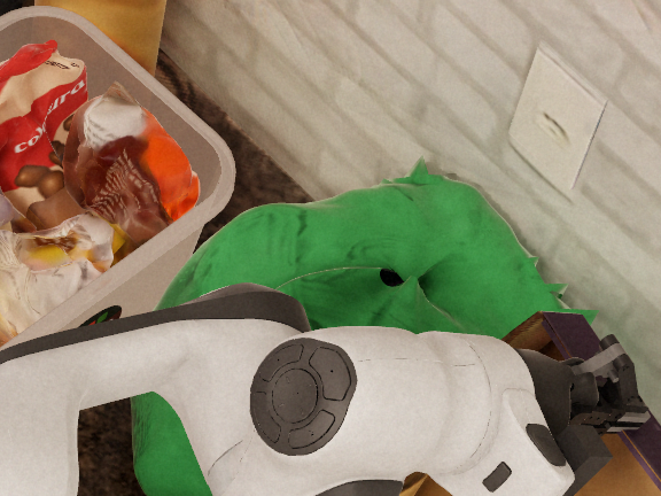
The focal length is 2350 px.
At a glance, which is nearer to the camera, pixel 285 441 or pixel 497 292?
pixel 285 441

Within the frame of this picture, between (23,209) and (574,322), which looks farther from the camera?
(23,209)

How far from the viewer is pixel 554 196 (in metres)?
1.986

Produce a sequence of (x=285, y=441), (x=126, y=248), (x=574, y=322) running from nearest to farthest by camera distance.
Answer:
(x=285, y=441)
(x=574, y=322)
(x=126, y=248)

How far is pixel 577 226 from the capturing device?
198.2 centimetres

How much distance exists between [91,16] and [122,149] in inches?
5.71

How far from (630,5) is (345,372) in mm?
555

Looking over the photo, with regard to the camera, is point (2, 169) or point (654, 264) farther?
point (2, 169)

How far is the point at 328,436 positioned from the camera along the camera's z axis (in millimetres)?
1341

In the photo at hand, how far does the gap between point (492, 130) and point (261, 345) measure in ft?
1.998

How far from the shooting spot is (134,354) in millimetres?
1404

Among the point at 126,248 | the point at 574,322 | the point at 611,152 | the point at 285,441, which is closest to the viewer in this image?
the point at 285,441

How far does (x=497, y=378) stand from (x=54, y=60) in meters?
0.779

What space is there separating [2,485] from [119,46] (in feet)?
3.125

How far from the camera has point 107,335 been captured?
1397 mm

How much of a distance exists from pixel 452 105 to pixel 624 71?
23.7 cm

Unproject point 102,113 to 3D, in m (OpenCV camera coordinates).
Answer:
(-0.200, -0.118, 2.058)

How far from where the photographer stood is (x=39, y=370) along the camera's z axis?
4.399 ft

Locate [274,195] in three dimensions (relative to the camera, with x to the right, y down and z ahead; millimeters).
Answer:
(-54, -51, 2289)

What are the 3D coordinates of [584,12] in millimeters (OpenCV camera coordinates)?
(198, -184, 1831)

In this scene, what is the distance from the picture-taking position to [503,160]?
2.016 metres

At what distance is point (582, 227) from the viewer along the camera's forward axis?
197.8 centimetres

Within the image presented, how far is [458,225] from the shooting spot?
1967mm
